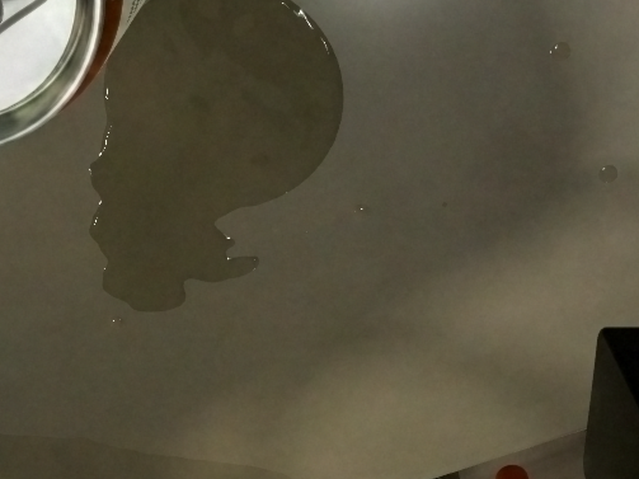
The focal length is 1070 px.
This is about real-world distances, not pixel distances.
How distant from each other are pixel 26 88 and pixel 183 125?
0.141m

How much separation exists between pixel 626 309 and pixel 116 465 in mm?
175

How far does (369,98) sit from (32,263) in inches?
4.54

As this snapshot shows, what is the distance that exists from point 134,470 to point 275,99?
5.50 inches

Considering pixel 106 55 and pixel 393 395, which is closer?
pixel 106 55

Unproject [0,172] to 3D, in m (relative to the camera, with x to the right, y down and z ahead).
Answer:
(-0.094, -0.020, 0.317)

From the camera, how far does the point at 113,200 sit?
12.62 inches

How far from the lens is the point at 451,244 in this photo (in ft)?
1.074

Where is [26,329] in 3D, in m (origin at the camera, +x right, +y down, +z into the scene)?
(-0.093, 0.028, 0.340)

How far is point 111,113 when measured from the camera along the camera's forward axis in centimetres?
30.9

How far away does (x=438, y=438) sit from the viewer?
0.358 m

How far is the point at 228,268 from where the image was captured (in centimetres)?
33.0

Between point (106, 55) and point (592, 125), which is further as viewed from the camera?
point (592, 125)

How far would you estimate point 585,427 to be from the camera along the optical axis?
0.356 meters

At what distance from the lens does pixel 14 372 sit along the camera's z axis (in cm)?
34.7

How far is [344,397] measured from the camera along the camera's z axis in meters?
0.351

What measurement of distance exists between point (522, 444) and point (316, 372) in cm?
7.4

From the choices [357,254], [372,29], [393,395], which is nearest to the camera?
[372,29]

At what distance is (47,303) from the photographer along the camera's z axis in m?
0.336

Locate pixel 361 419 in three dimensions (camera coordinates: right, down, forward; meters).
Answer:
(0.014, 0.059, 0.355)

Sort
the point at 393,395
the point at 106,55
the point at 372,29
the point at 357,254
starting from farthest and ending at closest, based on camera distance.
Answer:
the point at 393,395 → the point at 357,254 → the point at 372,29 → the point at 106,55

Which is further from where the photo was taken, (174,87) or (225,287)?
(225,287)

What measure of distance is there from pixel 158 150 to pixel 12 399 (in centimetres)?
10.2
